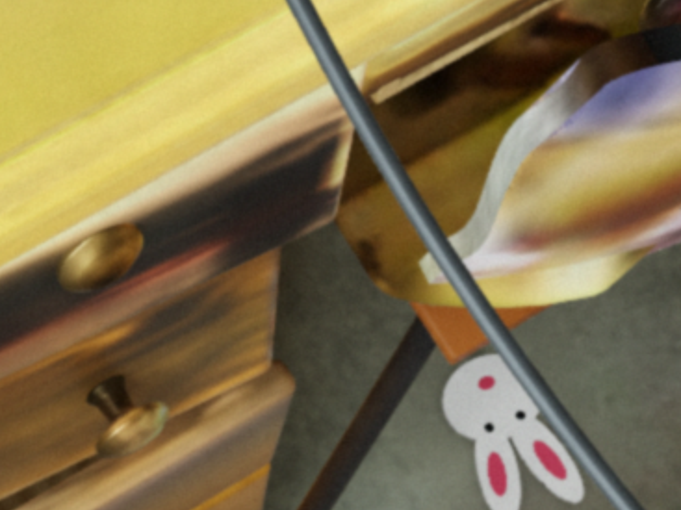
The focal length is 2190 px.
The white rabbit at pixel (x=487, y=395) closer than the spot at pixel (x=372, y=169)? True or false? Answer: False
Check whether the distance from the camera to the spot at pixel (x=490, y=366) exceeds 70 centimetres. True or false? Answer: True
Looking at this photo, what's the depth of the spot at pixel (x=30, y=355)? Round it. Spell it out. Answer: Seventy-one centimetres
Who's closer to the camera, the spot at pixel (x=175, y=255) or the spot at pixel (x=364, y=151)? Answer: The spot at pixel (x=175, y=255)
